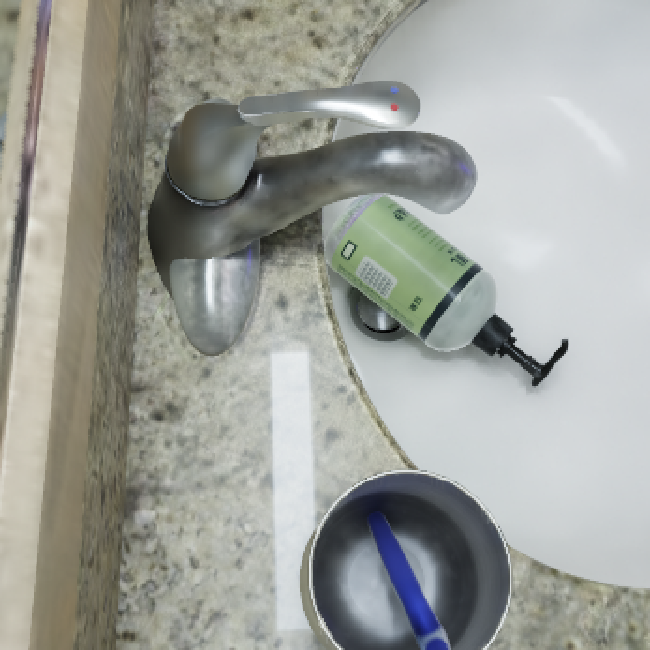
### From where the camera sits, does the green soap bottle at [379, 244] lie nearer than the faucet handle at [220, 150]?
no

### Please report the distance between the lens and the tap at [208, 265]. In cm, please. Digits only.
45.0

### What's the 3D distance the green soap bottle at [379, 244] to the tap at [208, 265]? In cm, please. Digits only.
15.9

